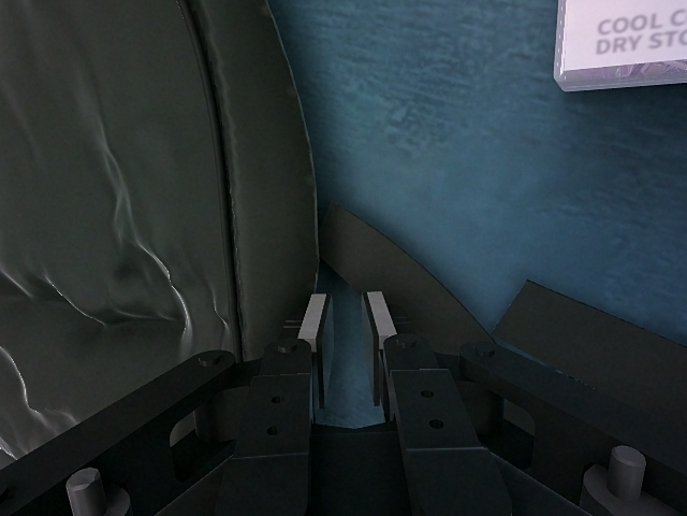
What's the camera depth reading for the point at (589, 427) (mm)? 84 millimetres
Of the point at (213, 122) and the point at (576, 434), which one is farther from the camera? the point at (213, 122)
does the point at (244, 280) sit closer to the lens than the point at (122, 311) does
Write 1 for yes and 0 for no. 1
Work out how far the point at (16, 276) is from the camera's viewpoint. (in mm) 209 millimetres
